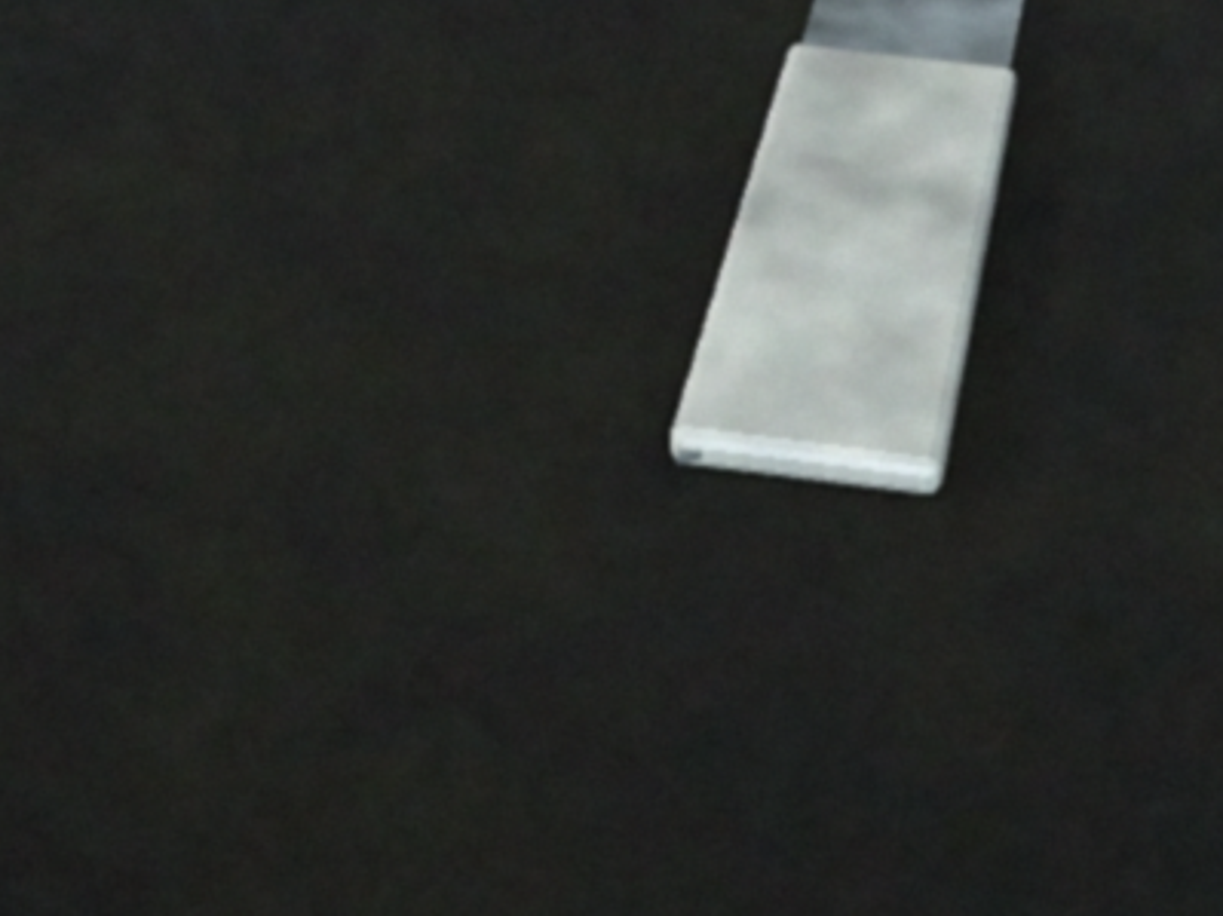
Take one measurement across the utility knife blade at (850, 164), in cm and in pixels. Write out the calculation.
Real size ≈ 2.0 cm
Endpoints: (760, 147), (996, 192)
Size in pixels = √((996 − 760)² + (192 − 147)²) = 240 px
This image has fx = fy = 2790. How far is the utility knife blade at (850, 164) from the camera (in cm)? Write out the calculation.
Depth = focal length × real size / size in pixels = 2790 × 2.0 / 240 = 23.2 cm
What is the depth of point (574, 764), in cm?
17.8
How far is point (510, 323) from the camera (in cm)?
21.1
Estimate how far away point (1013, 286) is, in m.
0.218
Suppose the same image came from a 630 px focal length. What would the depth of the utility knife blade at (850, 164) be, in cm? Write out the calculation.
Depth = focal length × real size / size in pixels = 630 × 2.0 / 240 = 5.2 cm
